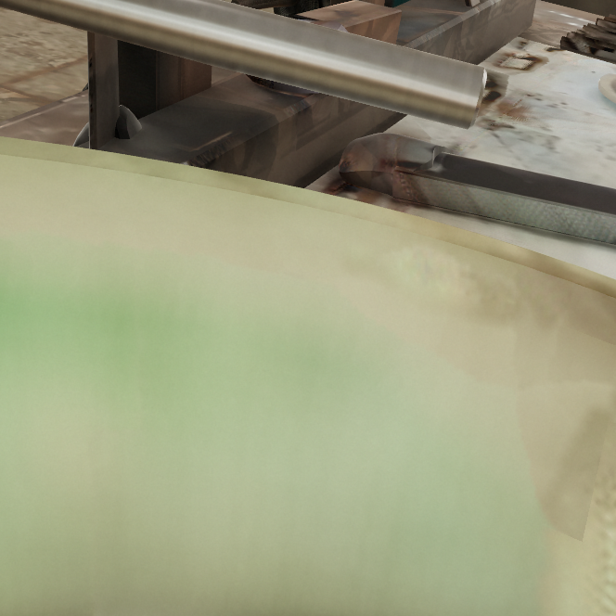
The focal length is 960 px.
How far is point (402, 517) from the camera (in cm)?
22.4
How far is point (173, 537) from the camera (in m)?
0.22
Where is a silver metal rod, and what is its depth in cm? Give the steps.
Pixel: (260, 32)
Edges: (224, 68), (240, 5)
Apparent span = sqrt((240 - 224)**2 + (68 - 5)**2) = 65 px
Actual span ~ 1.5 cm
Depth = focal length * actual span / apparent span = 960 * 1.5 / 65 = 22.2 cm
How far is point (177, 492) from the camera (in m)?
0.22
